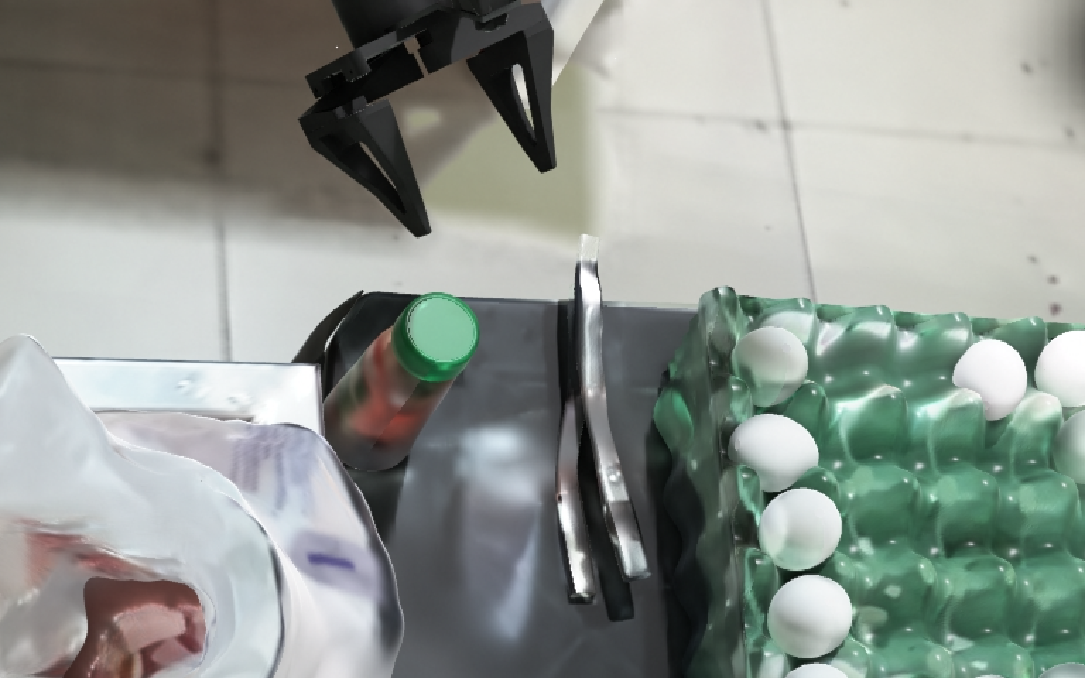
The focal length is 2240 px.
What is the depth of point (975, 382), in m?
1.27
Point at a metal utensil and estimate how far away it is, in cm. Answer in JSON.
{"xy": [584, 585], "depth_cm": 125.1}
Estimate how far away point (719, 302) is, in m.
1.24
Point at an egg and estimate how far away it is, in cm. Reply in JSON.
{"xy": [995, 358], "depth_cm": 127.9}
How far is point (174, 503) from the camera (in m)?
0.81
